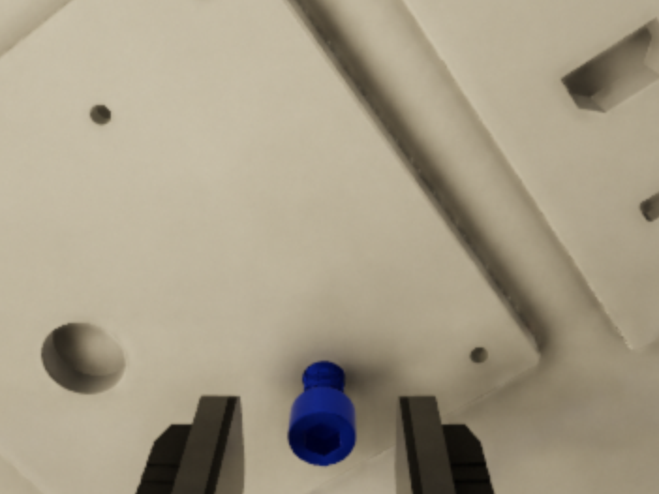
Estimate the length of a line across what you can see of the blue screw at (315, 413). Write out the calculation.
Real size ≈ 1.3 cm
Endpoints: (289, 413), (356, 413)
Size in the image = 356 - 289 = 67 px
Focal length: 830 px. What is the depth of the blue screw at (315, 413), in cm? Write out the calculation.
Depth = focal length * real size / size in the image = 830 * 1.3 / 67 = 16.1 cm
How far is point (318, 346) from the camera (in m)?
0.17
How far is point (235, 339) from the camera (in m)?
0.17
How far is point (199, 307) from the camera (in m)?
0.17
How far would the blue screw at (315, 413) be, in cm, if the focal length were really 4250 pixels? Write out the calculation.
Depth = focal length * real size / size in the image = 4250 * 1.3 / 67 = 82.5 cm
